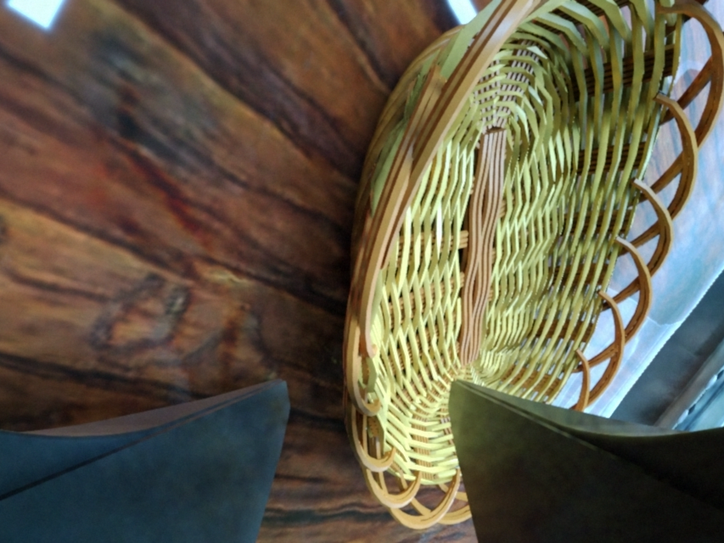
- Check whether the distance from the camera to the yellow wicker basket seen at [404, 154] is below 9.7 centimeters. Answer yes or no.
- yes
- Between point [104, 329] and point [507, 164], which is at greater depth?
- point [507, 164]
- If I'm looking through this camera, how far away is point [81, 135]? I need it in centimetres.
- ~8.3 centimeters
